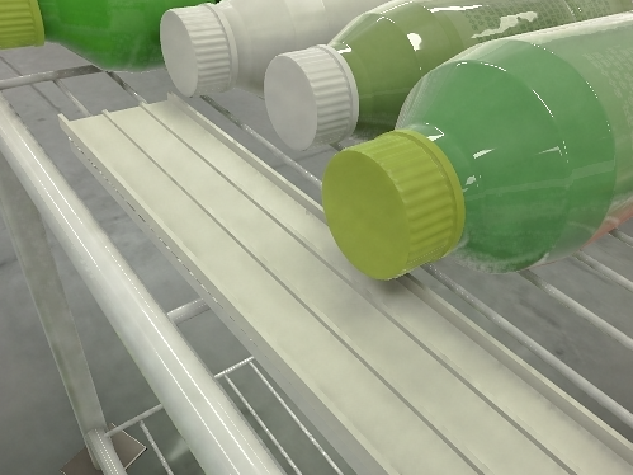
Query: From the white grooved strip at pixel (215, 306), how far is the green bottle at pixel (543, 122), in inches? Round it. Format: JSON
Result: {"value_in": 3}
Query: Given the wire rack at pixel (141, 324) and the point at (581, 396), return the one closer to the camera. Format: JSON
Result: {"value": "wire rack at pixel (141, 324)"}
Query: Say the depth of the green bottle at pixel (543, 122). In inches, please. Round it. Format: JSON
Result: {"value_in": 5}
Query: What's the depth to the point at (107, 130), in inches? Round it. Format: JSON
Result: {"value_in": 8}
Query: Please tell me the depth of the white grooved strip at pixel (215, 306) as seen from the camera. In inches, please. Round it. Format: JSON
Result: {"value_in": 5}
Query: In three-dimensional space, how far apart are the wire rack at pixel (141, 324) and the point at (350, 292), in inches? Round it. Format: JSON
Result: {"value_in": 2}
Query: If I'm looking through this camera, how far away is the point at (350, 292), in inches? Round it. Format: JSON
Result: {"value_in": 5}
Query: Tell me the distance from the viewpoint to the point at (150, 192). In inches, please. Round it. Format: JSON
Result: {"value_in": 7}
